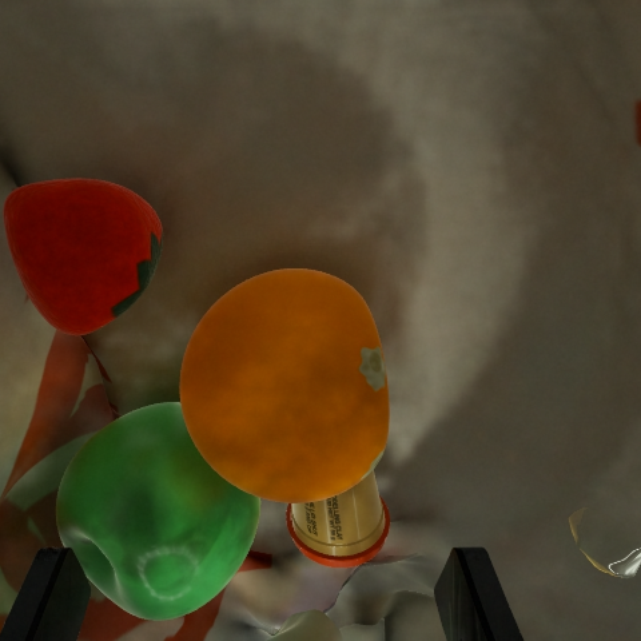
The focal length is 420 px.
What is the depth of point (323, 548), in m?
0.190
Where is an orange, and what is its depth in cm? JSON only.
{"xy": [270, 391], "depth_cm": 10.7}
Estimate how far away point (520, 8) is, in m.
0.110
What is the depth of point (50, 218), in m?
0.101
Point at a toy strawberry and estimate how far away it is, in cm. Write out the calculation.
Position in the image: (72, 245)
Edge pixels: (17, 272), (161, 224)
Span in the image = √((161 − 17)² + (272 − 224)²) = 152 px
Actual span ≈ 4.0 cm
Distance = focal length × actual span ÷ span in the image = 420 × 4.0 ÷ 152 = 11.1 cm
